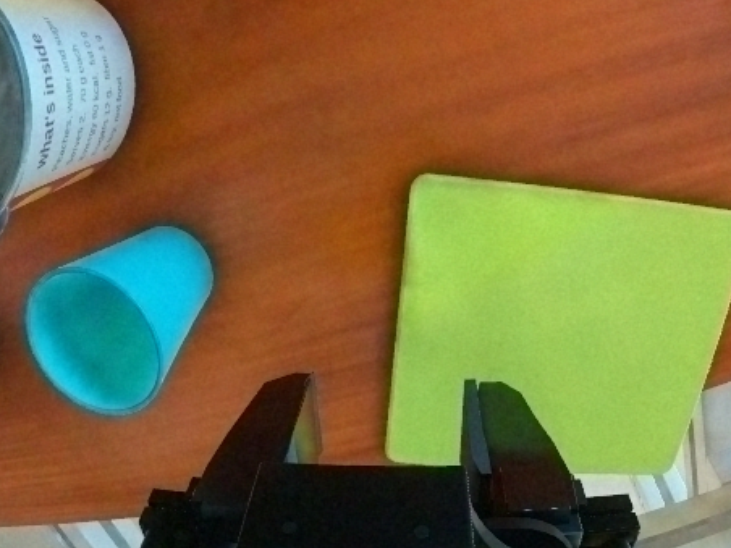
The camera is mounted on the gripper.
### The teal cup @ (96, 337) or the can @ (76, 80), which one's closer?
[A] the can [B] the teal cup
[A]

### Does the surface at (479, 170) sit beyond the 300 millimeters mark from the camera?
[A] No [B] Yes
[A]

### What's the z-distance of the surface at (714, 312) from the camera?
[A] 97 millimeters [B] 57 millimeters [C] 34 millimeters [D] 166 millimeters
[D]

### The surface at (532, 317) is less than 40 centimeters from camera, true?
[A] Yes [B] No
[A]

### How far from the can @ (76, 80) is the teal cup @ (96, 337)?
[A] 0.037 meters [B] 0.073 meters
[B]

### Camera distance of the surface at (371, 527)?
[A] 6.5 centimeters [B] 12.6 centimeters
[A]

